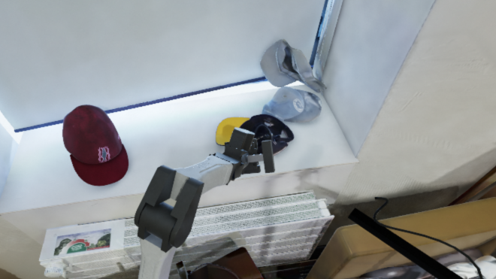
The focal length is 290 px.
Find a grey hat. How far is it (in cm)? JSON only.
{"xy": [274, 63], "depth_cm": 115.8}
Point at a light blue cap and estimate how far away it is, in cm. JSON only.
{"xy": [306, 104], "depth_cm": 114.0}
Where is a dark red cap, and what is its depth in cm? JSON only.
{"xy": [91, 158], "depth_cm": 95.8}
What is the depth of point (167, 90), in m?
1.166
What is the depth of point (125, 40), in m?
0.963
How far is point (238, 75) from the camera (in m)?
1.199
